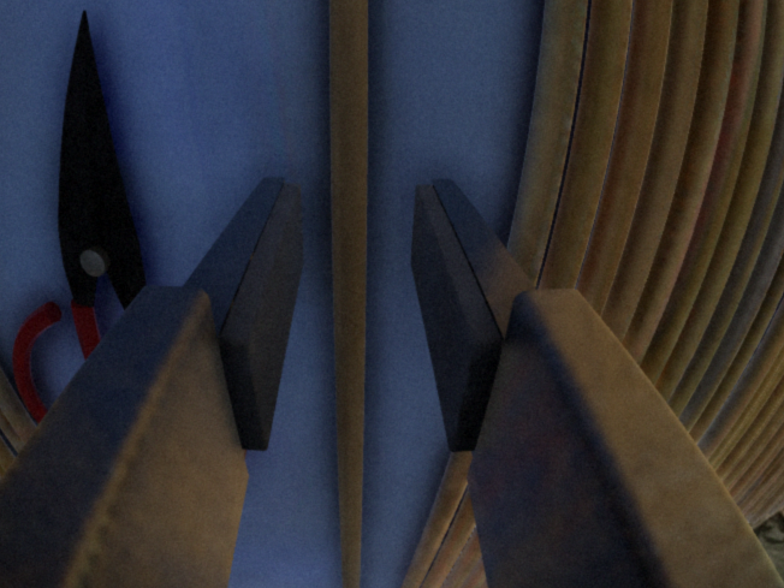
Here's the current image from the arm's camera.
| the tan stick @ (551, 59) lateral side vs the fingertips | right |
| sideways alignment to the red handled scissors @ (93, 174) | left 65 millimetres |
| fingertips nearer the spot at pixel (591, 302) or the spot at pixel (741, 477) | the spot at pixel (591, 302) |
| remaining stroke from the gripper tips to the tan stick @ (551, 59) | 12 millimetres |
| fingertip approach distance the red handled scissors @ (93, 174) | 15 millimetres |
